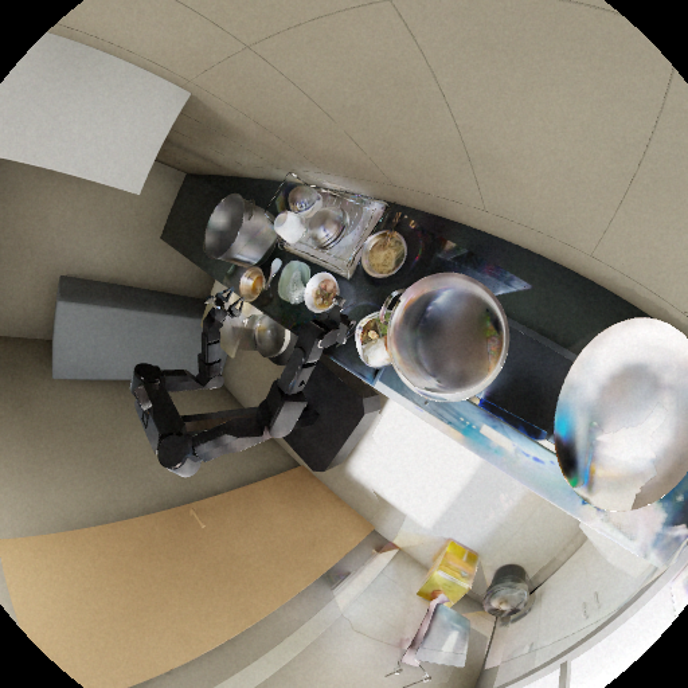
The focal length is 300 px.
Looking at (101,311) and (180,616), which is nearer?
(180,616)

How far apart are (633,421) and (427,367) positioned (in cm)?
63.4

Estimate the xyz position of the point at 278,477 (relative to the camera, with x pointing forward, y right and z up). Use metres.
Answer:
(1.857, -0.445, -0.913)

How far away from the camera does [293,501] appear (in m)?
1.697

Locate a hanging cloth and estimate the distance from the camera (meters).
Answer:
(444,637), 0.880 meters

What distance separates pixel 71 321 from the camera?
4.557 ft

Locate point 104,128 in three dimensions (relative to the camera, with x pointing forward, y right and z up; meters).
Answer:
(0.421, -0.594, 0.534)

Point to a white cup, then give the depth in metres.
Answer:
(294, 230), 1.117 metres

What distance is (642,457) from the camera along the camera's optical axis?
465 millimetres

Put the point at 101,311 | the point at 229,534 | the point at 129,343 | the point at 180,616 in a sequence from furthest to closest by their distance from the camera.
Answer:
the point at 129,343, the point at 101,311, the point at 229,534, the point at 180,616

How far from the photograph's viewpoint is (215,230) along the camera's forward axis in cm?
130.1

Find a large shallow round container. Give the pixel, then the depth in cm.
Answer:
(605, 415), 55.0 cm

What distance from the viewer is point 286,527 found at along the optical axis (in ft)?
4.817

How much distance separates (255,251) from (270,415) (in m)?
0.742

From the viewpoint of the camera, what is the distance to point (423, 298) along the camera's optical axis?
0.775 m

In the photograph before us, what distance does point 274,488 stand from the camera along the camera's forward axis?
5.708 feet

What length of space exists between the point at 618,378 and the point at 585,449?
0.682 ft

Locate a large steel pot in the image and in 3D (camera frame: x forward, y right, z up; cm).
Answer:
(230, 238), at (138.2, -58.2, 54.1)

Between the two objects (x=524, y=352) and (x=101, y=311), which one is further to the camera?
(x=101, y=311)

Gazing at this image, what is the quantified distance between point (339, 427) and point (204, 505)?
89.8cm

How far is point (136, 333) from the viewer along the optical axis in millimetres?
1843
